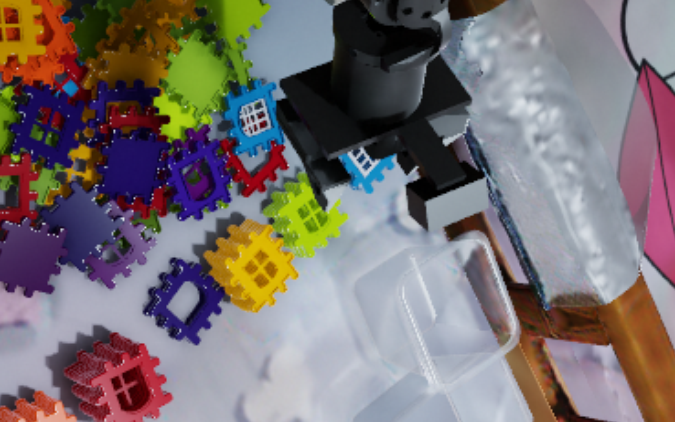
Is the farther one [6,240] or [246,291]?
[246,291]

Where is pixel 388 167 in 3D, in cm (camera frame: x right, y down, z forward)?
(4.1, -3.5, 121.3)

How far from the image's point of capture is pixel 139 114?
1.085 m

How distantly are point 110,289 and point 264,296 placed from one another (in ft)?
0.383

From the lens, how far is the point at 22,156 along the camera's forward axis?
103.5 cm

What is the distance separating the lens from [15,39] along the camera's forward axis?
1044 mm

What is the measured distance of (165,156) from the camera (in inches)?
43.47

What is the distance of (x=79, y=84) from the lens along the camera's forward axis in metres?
1.076

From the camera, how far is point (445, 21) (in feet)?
2.786

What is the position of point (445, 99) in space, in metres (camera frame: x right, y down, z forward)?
(0.067, -0.069, 0.943)

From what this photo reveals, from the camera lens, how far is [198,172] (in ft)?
3.707

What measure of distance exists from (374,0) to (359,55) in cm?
5.8

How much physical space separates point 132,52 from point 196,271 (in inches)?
6.70

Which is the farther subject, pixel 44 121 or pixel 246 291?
pixel 246 291

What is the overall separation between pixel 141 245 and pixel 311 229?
0.154 m

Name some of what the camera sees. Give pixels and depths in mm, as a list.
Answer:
- plastic wrapping (584, 211): 1260 mm
- small clear box (460, 278): 1234 mm

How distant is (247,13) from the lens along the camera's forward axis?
45.34 inches

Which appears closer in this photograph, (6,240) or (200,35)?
(6,240)
